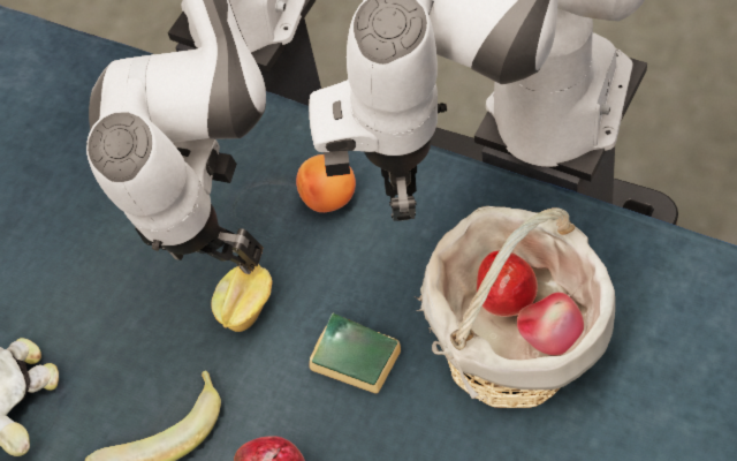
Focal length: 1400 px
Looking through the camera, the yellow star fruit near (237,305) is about 1.76 meters away.
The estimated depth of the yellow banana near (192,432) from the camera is 1.70 meters.
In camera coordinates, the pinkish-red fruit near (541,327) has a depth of 1.65 meters.
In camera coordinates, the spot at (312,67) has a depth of 2.20 meters.
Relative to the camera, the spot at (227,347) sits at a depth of 1.79 meters.
